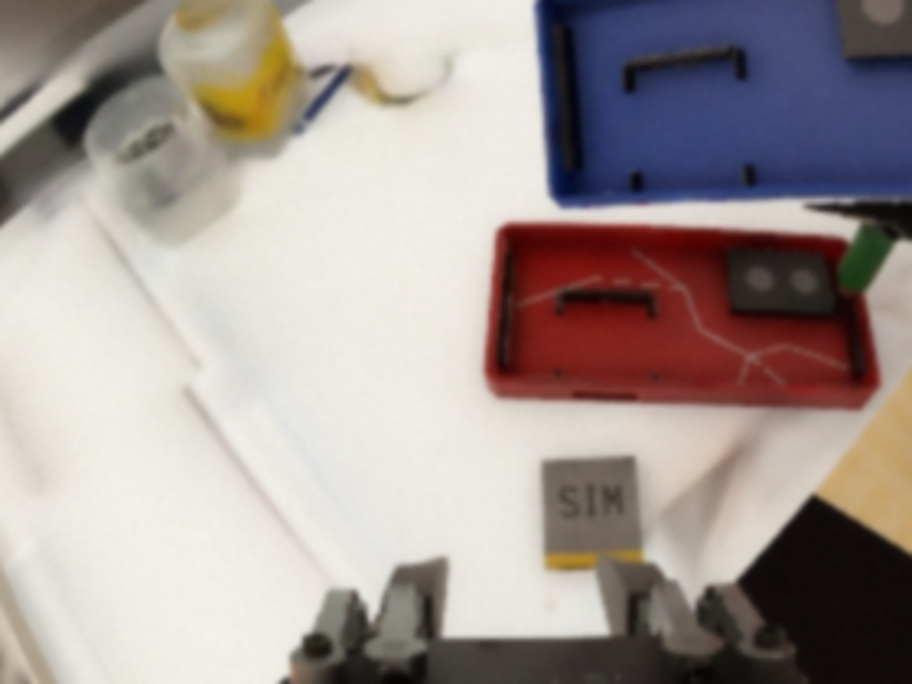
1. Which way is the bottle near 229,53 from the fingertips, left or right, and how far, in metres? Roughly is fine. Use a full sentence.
Taken left-right from the claw, the bottle near 229,53 is located 0.14 metres to the left.
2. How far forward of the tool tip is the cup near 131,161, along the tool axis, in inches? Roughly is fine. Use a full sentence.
Measured along the approach axis, the fingertips are short of the cup near 131,161 by 5 inches.
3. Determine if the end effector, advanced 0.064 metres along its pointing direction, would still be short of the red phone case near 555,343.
yes
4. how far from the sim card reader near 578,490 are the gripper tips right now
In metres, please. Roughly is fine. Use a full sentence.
The sim card reader near 578,490 sits 0.06 metres from the gripper's fingertips.
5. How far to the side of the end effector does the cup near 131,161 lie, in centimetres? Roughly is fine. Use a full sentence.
Measured left/right from the fingertips, the cup near 131,161 sits 21 centimetres to the left.
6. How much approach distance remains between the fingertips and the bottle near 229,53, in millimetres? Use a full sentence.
Along the gripper's pointing direction, the bottle near 229,53 lies ahead of the fingertips by 109 millimetres.
